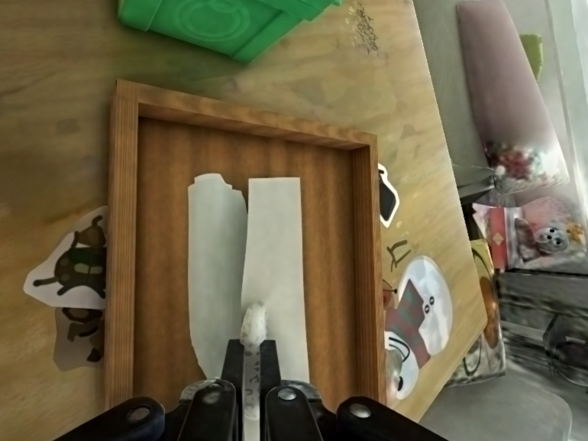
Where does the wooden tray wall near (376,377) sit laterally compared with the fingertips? right 8 cm
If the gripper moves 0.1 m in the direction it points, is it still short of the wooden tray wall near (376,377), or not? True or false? false
